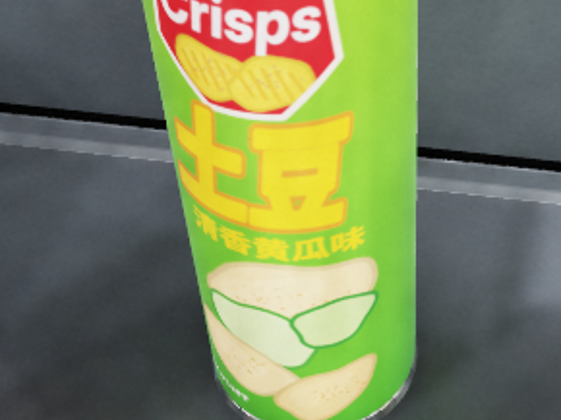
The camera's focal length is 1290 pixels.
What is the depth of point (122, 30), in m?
0.46
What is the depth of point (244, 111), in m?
0.30
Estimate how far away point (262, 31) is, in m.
0.28
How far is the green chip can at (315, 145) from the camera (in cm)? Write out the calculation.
True size ≈ 6.4 cm
Edge pixels: (172, 153), (415, 140)
Size in pixels = √((415 − 172)² + (153 − 140)²) = 243 px
Depth = focal length × true size ÷ size in pixels = 1290 × 6.4 ÷ 243 = 34.0 cm
